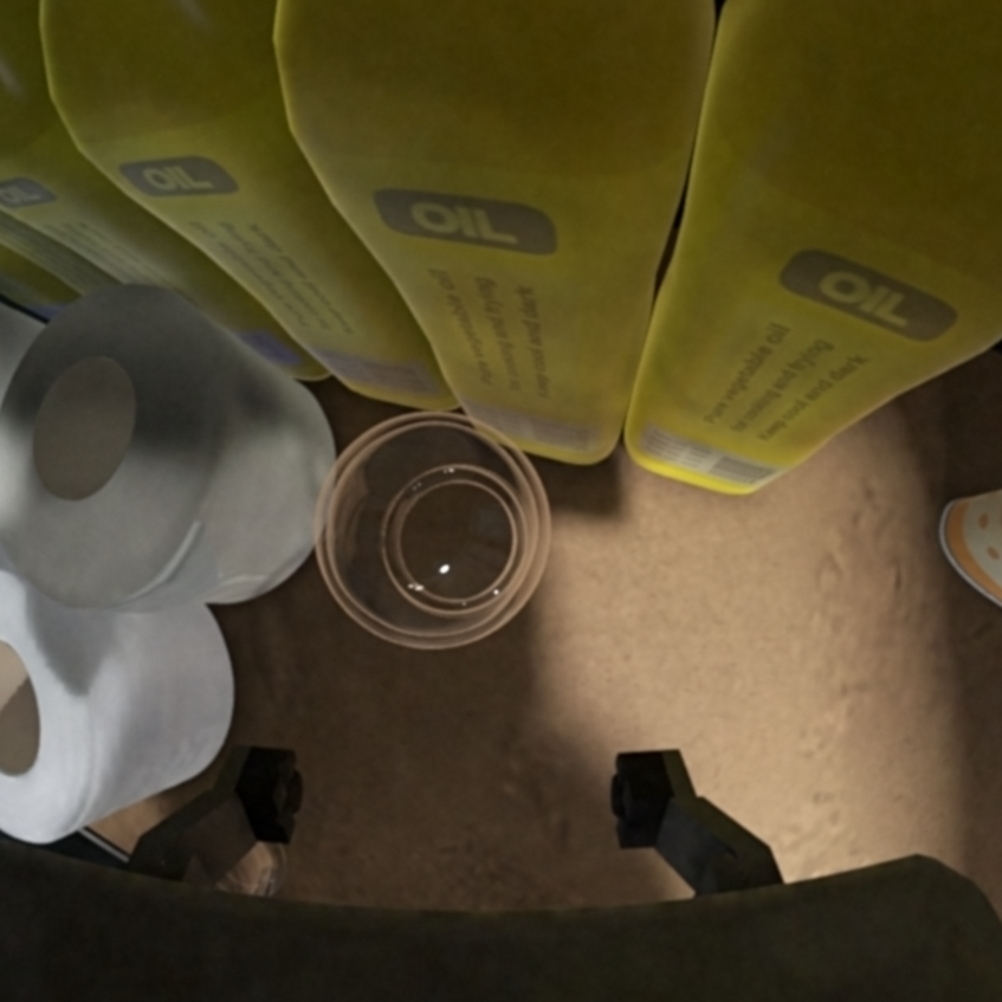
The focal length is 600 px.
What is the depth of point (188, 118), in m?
0.07
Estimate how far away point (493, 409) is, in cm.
17.9
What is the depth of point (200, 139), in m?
0.07
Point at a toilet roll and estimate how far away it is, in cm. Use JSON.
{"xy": [17, 676], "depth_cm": 19.4}
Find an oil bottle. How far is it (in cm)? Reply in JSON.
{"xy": [491, 69], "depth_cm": 4.7}
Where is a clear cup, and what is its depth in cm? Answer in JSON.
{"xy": [448, 562], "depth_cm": 15.2}
